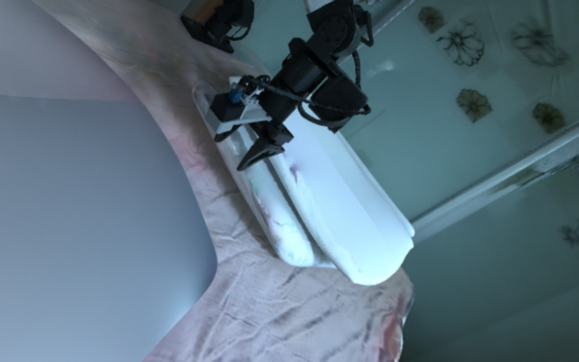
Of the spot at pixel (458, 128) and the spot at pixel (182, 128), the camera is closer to the spot at pixel (182, 128).
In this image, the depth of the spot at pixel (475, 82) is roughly 1341 millimetres.
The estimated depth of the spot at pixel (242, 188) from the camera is 601 millimetres.
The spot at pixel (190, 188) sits 499 millimetres from the camera.
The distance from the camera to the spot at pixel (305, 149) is 717 millimetres.
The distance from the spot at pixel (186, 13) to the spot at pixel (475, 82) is 1406 millimetres.
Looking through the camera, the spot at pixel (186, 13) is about 1808 millimetres away.
